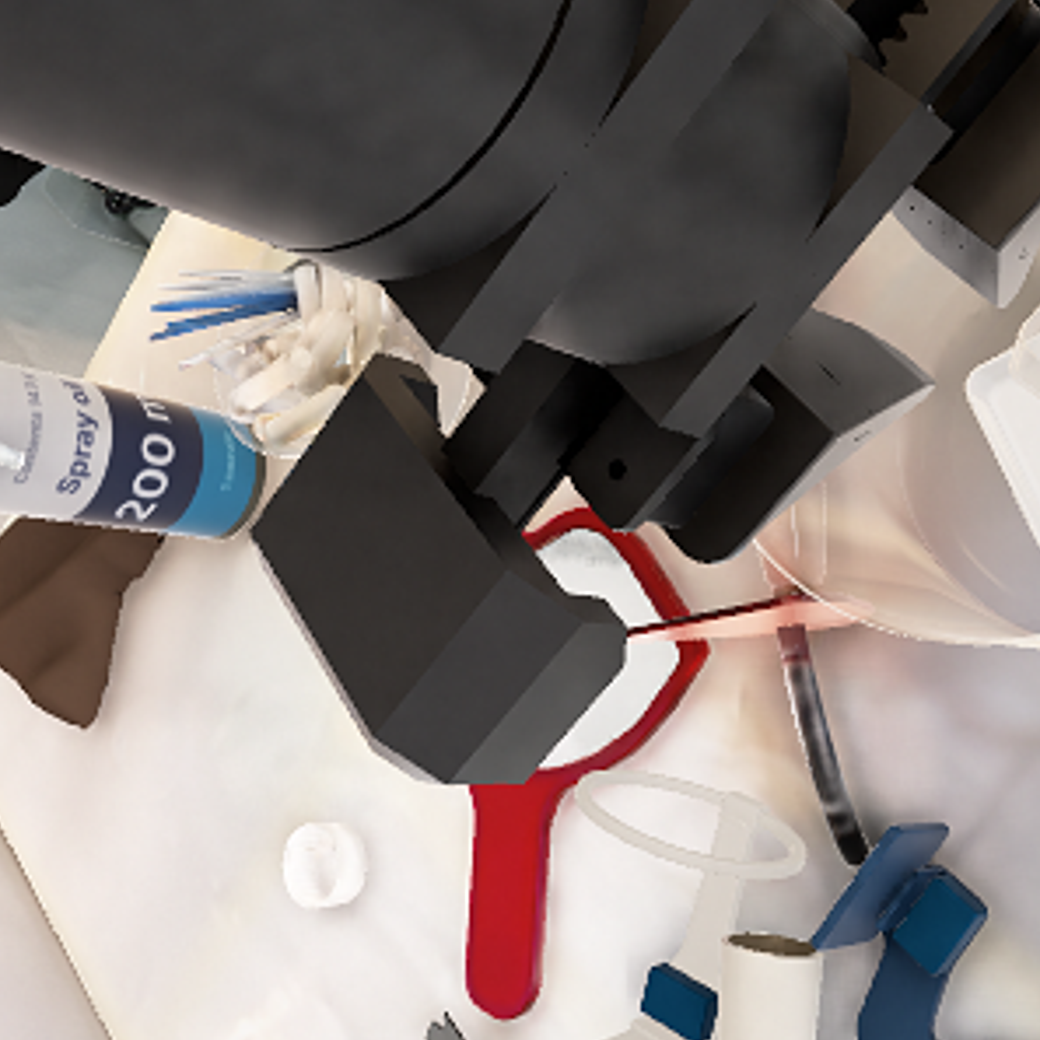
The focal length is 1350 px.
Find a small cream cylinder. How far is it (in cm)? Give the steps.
Position in the image: (761, 985)
Edges: (718, 1011), (818, 1011)
Span in pixels = 818 - 718 = 100 px
True span ≈ 2.6 cm
Distance = focal length · true span / span in pixels = 1350 · 2.6 / 100 = 35.1 cm
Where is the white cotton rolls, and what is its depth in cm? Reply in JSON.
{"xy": [330, 330], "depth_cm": 44.9}
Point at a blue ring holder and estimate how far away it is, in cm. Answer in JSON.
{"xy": [950, 915], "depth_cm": 33.3}
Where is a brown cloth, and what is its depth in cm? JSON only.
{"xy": [71, 611], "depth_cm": 57.9}
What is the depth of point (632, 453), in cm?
18.8
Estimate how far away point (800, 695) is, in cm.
35.6
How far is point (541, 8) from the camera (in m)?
0.116
